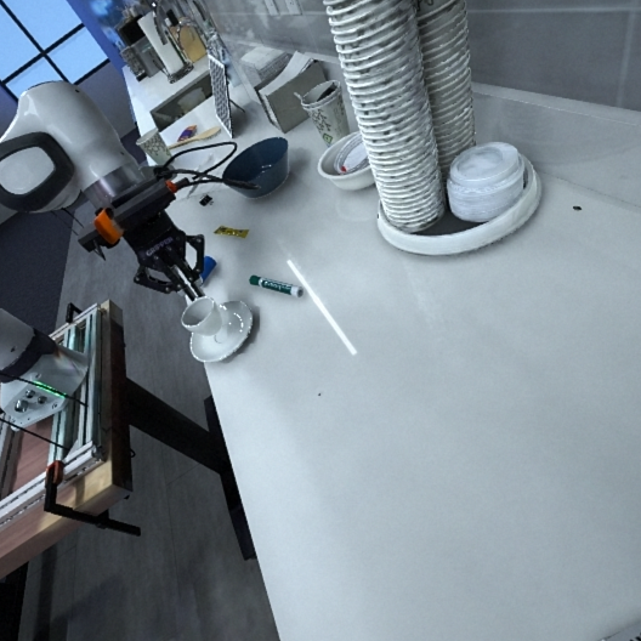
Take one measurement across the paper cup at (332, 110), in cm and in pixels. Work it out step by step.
Physical span ≈ 7.5 cm
Endpoints: (313, 122), (344, 104)
Span in the image = √((344 − 313)² + (122 − 104)²) = 36 px
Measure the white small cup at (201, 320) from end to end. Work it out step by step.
Physical span ≈ 5.9 cm
Endpoints: (195, 333), (213, 298)
Span in the image = √((213 − 195)² + (333 − 298)²) = 39 px
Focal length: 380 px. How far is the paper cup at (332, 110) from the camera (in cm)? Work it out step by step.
Depth = focal length × physical span / span in the image = 380 × 7.5 / 36 = 79.2 cm
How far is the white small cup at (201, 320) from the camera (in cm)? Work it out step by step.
Depth = focal length × physical span / span in the image = 380 × 5.9 / 39 = 57.5 cm
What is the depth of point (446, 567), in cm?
32.8
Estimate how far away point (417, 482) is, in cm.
37.9
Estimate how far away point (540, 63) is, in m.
0.478
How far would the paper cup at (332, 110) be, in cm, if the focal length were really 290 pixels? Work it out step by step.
Depth = focal length × physical span / span in the image = 290 × 7.5 / 36 = 60.4 cm
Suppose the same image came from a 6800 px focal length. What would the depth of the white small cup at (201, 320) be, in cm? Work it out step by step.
Depth = focal length × physical span / span in the image = 6800 × 5.9 / 39 = 1028.7 cm
